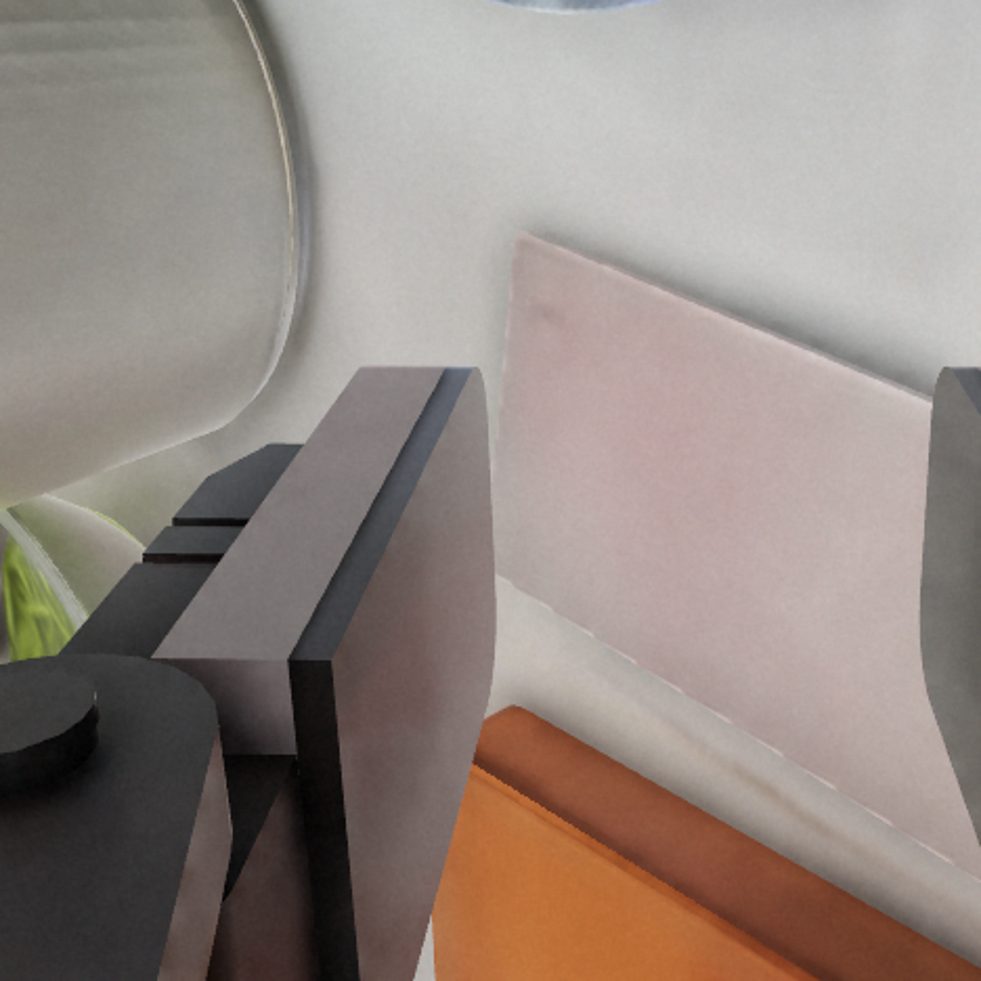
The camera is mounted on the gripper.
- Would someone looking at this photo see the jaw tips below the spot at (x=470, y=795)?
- No.
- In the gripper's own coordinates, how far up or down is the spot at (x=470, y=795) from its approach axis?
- For the arm to point straight at the spot at (x=470, y=795), its up/down shift in the gripper's own frame is 14.2 centimetres down.
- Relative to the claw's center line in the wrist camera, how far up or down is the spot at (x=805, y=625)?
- It's 8.5 centimetres down.
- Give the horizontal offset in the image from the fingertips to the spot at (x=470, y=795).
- About 4.5 centimetres to the left.
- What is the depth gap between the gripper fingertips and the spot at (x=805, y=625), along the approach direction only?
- 14.6 centimetres from the fingertips.
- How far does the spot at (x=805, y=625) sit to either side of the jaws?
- Roughly 2.1 centimetres to the right for the spot at (x=805, y=625).
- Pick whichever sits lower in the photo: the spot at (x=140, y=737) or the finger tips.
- The spot at (x=140, y=737) is lower in the photo.
